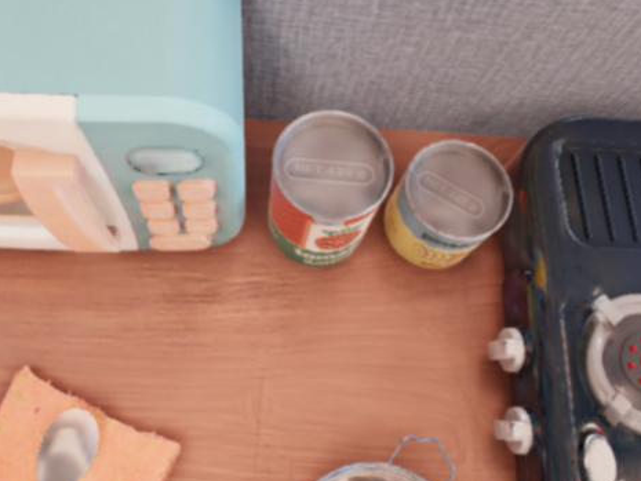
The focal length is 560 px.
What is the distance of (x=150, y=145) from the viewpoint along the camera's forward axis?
241mm

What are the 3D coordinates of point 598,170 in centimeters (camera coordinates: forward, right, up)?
(37.3, 17.9, 4.4)

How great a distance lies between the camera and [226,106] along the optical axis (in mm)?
244

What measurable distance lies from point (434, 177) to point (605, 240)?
0.378ft

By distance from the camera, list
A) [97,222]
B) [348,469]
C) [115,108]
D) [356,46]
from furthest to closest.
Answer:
[356,46], [348,469], [97,222], [115,108]

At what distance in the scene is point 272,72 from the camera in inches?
14.55

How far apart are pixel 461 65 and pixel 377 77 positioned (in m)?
0.053

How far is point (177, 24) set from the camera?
0.790ft

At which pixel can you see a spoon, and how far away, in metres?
(55,470), 0.300 metres

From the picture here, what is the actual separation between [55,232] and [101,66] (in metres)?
0.094

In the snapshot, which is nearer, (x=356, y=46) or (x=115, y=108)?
(x=115, y=108)

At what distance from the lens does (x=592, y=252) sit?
349 millimetres

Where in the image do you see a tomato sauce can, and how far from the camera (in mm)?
[305, 217], 301 mm

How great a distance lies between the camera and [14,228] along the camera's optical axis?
0.325 meters

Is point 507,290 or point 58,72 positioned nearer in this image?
point 58,72

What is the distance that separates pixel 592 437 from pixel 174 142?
0.882 feet

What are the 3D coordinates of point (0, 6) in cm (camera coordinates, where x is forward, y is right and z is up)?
(23.2, -13.0, 9.4)

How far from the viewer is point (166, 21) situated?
0.787ft

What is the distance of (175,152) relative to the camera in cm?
24.6
